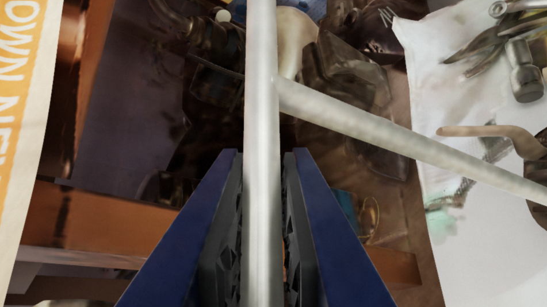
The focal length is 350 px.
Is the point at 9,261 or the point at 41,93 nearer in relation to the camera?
the point at 9,261

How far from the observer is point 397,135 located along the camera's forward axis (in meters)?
0.103

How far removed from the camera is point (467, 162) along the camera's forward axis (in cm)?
12.2

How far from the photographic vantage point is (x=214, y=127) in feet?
2.861

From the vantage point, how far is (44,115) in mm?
208

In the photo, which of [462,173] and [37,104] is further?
[37,104]

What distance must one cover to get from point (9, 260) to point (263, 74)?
166 millimetres

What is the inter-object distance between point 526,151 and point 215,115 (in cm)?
73.8

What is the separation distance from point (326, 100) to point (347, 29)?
2.366 feet

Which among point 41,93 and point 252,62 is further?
point 41,93

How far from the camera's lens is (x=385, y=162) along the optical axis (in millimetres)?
642

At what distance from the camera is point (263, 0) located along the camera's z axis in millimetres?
91

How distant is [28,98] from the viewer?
8.73 inches

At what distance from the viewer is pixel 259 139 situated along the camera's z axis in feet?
0.240

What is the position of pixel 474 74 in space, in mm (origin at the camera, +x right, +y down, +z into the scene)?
(277, -109, 483)

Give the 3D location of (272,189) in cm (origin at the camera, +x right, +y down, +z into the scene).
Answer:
(0.0, 0.7, 6.9)

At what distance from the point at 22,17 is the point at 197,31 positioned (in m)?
0.434
